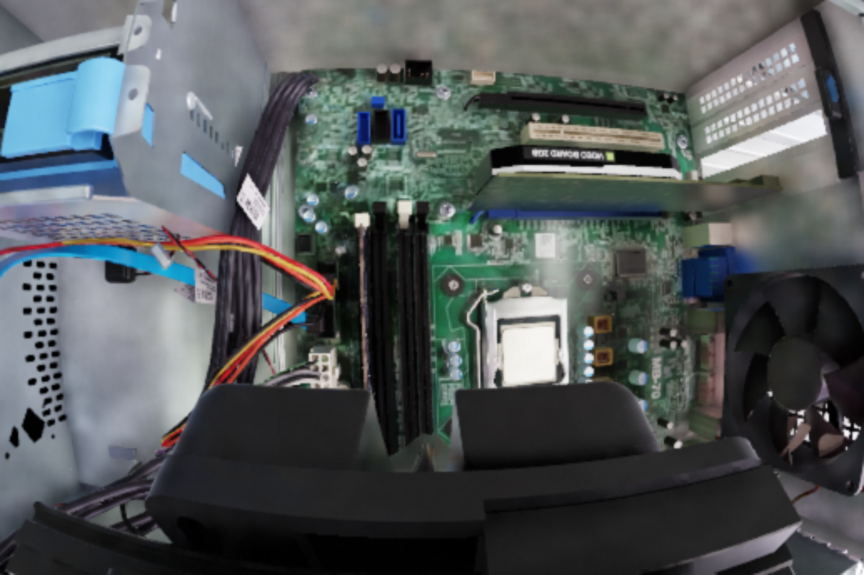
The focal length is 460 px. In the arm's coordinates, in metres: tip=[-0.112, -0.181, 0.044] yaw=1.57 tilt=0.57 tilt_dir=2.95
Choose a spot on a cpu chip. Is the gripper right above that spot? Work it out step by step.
Cpu chip: at (521, 339)
Spot straight below the gripper: (411, 395)
Gap right in the image ~ 0.056 m
Gap up in the image ~ 0.028 m
Image right, in the arm's axes = (cos(yaw), sin(yaw)) = (cos(1.57), sin(1.57)) = (0.001, 1.000)
Image up, in the arm's axes = (-sin(yaw), cos(yaw)) = (-1.000, 0.001)
Move = gap right * image right + gap up * image up = 0.056 * (0.001, 1.000) + 0.028 * (-1.000, 0.001) = (-0.028, 0.056) m
Goal = tip + move = (-0.112, -0.181) + (-0.028, 0.056) = (-0.140, -0.125) m
Length of the move = sqrt((-0.028)**2 + 0.056**2) = 0.063 m
Lined up (within 0.02 m)? 0.063 >= 0.02, so no
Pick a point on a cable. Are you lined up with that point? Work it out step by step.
Cable: at (222, 242)
Spot straight below the gripper: (411, 395)
Gap right in the image ~ -0.080 m
Gap up in the image ~ 0.073 m
Image right, in the arm's axes = (cos(yaw), sin(yaw)) = (cos(1.57), sin(1.57)) = (0.001, 1.000)
Image up, in the arm's axes = (-sin(yaw), cos(yaw)) = (-1.000, 0.001)
Move = gap right * image right + gap up * image up = -0.080 * (0.001, 1.000) + 0.073 * (-1.000, 0.001) = (-0.073, -0.080) m
Goal = tip + move = (-0.112, -0.181) + (-0.073, -0.080) = (-0.185, -0.261) m
Length of the move = sqrt((-0.073)**2 + (-0.080)**2) = 0.108 m
Lined up (within 0.02 m)? 0.108 >= 0.02, so no
